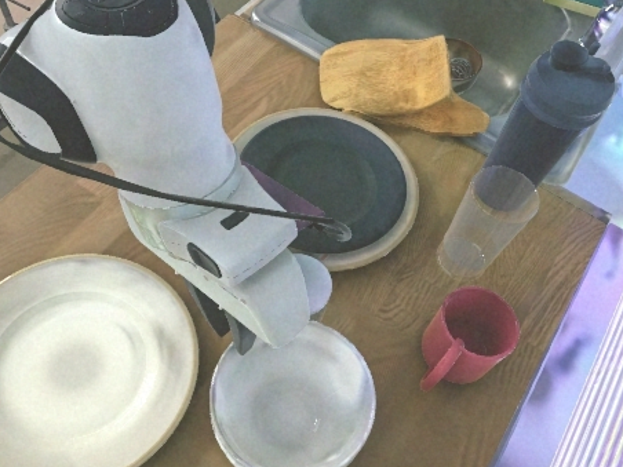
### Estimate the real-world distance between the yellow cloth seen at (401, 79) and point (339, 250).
about 291 millimetres

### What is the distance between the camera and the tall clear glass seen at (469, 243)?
about 666 millimetres

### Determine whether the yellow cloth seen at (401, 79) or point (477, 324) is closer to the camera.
point (477, 324)

